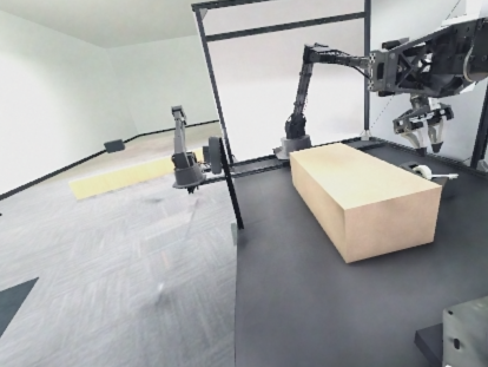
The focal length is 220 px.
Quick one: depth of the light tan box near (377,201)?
roughly 0.393 metres
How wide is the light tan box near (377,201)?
roughly 0.270 metres
